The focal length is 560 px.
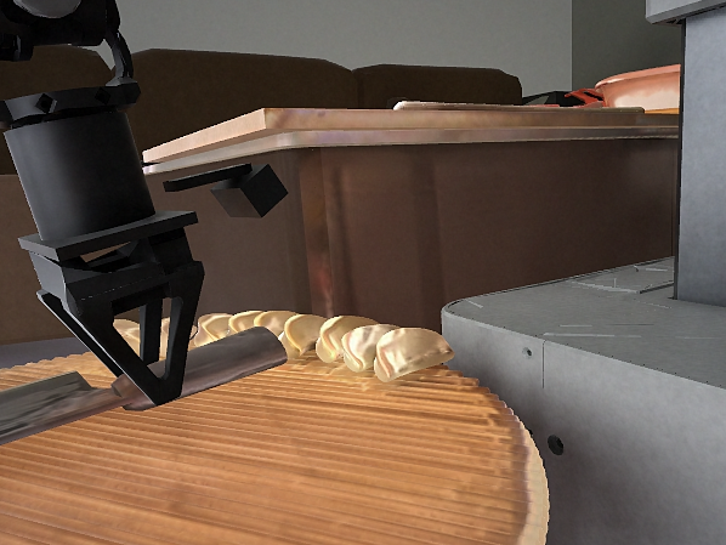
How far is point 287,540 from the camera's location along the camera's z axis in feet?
0.695

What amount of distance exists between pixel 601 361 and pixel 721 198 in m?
0.212

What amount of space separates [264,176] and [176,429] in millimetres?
155

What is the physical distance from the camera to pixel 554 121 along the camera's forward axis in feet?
2.264

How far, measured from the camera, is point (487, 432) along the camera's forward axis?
0.295 meters

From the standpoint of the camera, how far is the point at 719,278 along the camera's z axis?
0.474 meters

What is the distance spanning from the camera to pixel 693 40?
1.533 feet

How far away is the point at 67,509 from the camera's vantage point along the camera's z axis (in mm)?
244

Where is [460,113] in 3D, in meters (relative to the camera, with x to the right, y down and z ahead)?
(0.105, -0.171, 0.608)

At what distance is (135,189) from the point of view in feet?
0.938

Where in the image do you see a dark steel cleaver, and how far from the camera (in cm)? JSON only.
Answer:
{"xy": [35, 413], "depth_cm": 29.9}

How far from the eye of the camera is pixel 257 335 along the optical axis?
0.362 meters

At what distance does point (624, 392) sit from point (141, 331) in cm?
29.9

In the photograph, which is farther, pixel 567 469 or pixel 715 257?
pixel 715 257

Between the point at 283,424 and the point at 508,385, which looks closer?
the point at 283,424

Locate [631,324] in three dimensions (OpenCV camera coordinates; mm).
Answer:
(206, 40, 430)

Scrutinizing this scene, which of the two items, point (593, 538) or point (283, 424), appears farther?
point (593, 538)

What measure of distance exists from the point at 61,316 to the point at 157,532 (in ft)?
0.465
